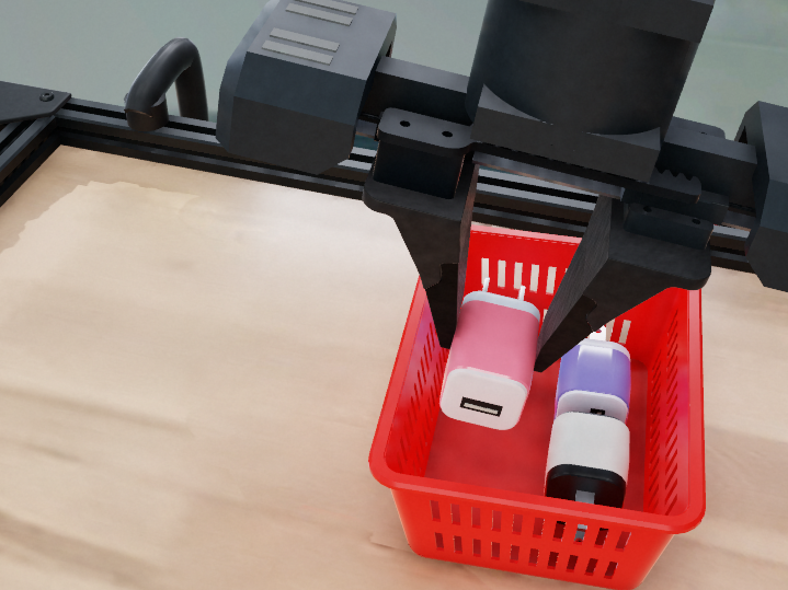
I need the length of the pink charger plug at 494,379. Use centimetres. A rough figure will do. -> 4 cm
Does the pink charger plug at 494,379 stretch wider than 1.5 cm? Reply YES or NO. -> YES
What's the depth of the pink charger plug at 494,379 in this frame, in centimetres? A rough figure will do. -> 36 cm
